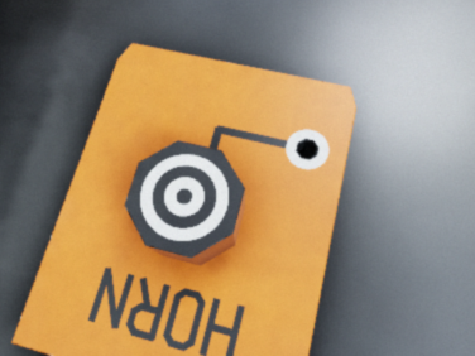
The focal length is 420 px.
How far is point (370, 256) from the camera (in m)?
0.127
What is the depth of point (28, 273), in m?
0.133
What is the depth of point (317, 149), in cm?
12.9
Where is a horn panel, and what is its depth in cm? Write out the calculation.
Location: (200, 143)
Opposite edges: (67, 194), (329, 246)
Size in the image = √((329 − 67)² + (246 − 194)²) = 267 px
True size ≈ 8.0 cm
Depth = focal length × true size / size in the image = 420 × 8.0 / 267 = 12.6 cm
